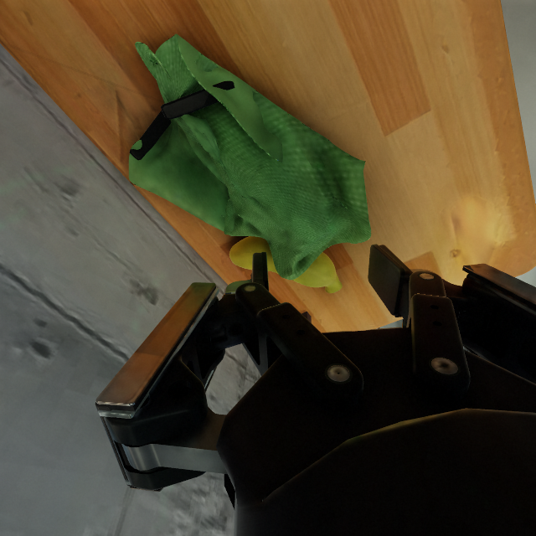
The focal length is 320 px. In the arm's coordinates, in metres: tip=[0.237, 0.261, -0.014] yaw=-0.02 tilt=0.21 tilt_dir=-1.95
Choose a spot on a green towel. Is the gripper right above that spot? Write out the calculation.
Green towel: at (229, 152)
Where the gripper would land: (311, 229)
Gap right in the picture ≈ -0.050 m
Gap up in the picture ≈ 0.044 m
Picture right, in the arm's axes = (cos(yaw), sin(yaw)) = (cos(-0.02), sin(-0.02)) = (1.000, -0.020)
Picture up, in the arm's axes = (-sin(yaw), cos(yaw)) = (0.020, 1.000)
Move = gap right × picture right + gap up × picture up = -0.050 × (1.000, -0.020) + 0.044 × (0.020, 1.000) = (-0.049, 0.045) m
Target = tip + move = (0.237, 0.261) + (-0.049, 0.045) = (0.188, 0.306) m
Distance to move = √((-0.049)² + 0.045²) = 0.067 m
Lined up (within 0.02 m)? 0.067 ≥ 0.02, so no
